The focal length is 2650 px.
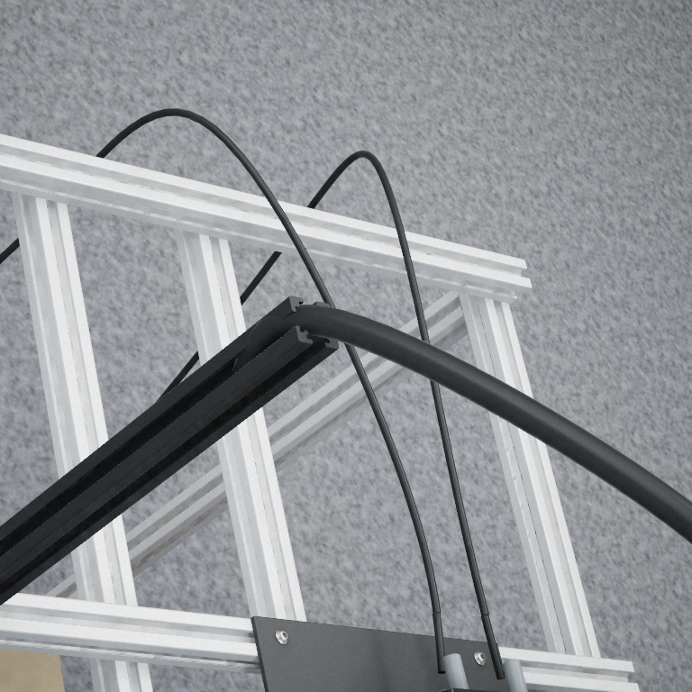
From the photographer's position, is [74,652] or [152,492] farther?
[152,492]

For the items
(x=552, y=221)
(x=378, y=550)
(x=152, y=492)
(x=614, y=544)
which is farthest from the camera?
(x=552, y=221)

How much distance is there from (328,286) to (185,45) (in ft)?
0.853

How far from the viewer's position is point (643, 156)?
282.0cm

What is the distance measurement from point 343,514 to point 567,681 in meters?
0.861

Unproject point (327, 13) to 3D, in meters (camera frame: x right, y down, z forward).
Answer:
(-0.018, -0.325, 2.585)

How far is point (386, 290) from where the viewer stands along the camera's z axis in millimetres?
2437

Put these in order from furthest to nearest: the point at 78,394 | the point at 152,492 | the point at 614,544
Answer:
the point at 614,544 → the point at 152,492 → the point at 78,394

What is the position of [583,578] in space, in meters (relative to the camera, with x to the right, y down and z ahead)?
(0.217, 0.212, 2.417)

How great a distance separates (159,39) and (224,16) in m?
0.100

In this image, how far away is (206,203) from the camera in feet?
4.608

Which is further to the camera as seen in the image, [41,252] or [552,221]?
[552,221]

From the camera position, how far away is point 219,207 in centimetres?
140.9

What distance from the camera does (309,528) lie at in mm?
2220

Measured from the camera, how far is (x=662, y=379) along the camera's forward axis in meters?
2.646

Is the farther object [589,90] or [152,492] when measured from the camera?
[589,90]

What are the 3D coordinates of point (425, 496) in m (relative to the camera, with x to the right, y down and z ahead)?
(0.070, 0.132, 2.334)

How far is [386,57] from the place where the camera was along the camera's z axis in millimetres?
2611

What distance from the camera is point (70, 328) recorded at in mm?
1333

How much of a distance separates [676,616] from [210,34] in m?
0.694

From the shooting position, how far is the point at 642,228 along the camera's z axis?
2.753 metres

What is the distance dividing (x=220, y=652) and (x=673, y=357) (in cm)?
147.9

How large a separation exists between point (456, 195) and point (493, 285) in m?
1.043
